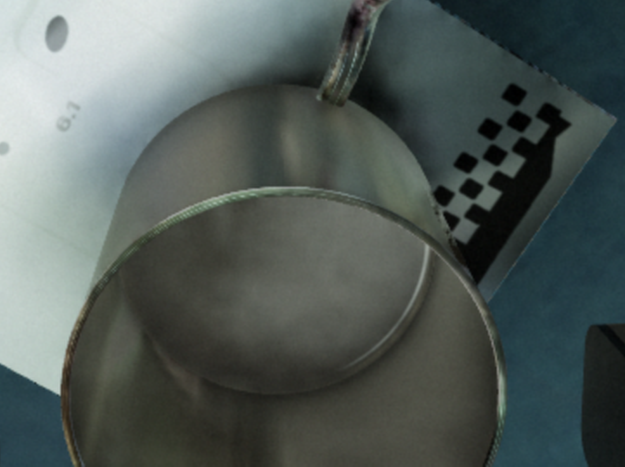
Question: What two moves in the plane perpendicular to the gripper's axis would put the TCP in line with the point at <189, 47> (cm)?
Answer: left: 1.9cm, up: 4.3cm

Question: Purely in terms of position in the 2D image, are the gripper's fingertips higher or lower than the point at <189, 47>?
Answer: lower

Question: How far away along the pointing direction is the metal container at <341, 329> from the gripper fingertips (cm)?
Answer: ~7.0cm

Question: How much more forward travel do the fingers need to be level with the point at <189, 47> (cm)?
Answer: ~7.1cm

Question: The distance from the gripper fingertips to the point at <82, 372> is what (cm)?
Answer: ~3.4cm

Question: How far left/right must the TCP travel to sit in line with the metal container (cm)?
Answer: right: 1.4cm

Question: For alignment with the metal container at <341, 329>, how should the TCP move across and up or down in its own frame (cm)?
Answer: right: 1.4cm, down: 2.0cm

